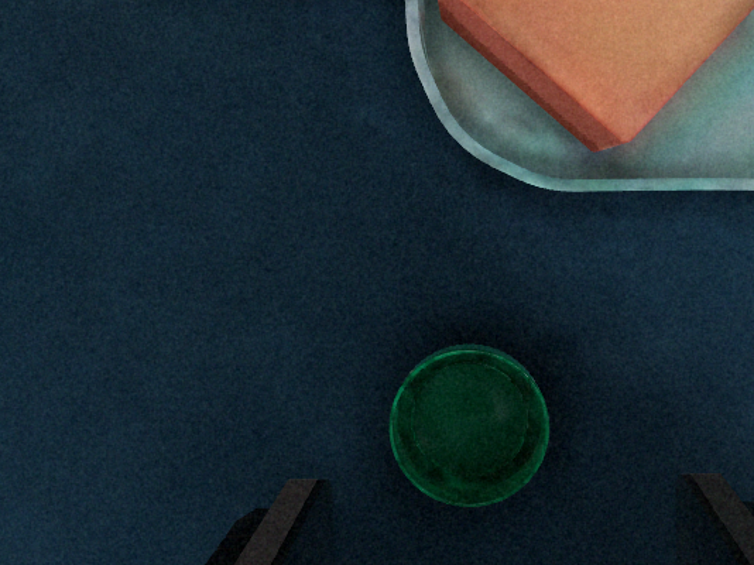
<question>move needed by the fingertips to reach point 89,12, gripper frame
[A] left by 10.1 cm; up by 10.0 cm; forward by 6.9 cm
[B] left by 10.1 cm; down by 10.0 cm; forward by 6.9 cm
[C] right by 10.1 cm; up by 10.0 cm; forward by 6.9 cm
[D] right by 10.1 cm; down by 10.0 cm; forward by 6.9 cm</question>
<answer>A</answer>
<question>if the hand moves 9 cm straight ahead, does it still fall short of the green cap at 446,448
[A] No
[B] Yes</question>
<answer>A</answer>
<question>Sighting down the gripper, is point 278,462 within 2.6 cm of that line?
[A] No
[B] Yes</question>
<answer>A</answer>
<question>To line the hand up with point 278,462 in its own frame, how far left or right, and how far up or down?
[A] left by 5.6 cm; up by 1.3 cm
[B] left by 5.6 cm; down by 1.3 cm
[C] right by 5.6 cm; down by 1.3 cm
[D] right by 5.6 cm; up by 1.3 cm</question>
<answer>B</answer>
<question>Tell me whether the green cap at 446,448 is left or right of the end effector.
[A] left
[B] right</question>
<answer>A</answer>
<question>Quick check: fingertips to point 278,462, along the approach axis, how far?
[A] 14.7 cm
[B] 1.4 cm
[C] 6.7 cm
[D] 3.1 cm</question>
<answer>C</answer>
